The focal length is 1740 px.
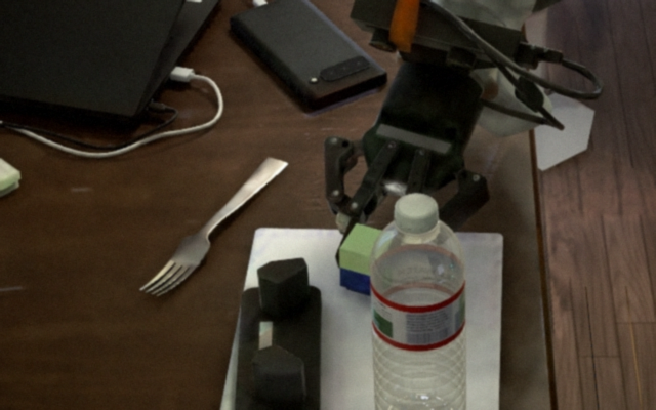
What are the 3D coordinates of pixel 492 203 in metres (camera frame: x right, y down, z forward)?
(0.135, -0.001, 1.430)

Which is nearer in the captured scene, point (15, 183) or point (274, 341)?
point (274, 341)

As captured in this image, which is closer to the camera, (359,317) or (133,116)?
(359,317)

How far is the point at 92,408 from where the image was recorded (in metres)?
1.269

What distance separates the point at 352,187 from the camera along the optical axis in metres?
1.456

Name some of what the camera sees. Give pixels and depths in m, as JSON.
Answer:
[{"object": "clear water bottle", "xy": [409, 312], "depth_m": 1.129}, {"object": "silver fork", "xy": [191, 247], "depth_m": 1.393}, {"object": "white plug", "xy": [178, 74], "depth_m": 1.578}, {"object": "phone", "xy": [322, 50], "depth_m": 1.594}]

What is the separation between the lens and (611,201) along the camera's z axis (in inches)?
103.26

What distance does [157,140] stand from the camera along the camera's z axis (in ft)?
4.987

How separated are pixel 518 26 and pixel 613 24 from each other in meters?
1.643

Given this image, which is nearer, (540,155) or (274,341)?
(274,341)

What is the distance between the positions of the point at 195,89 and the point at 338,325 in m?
0.353

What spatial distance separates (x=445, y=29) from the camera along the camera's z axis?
4.259ft

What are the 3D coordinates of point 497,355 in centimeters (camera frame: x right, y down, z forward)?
(12.5, 11.1, 128.1)

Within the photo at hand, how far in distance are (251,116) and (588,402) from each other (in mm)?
927

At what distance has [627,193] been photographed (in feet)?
8.648

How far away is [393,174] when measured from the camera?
1.345 m

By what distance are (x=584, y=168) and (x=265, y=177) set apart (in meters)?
1.303

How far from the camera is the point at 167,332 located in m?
1.328
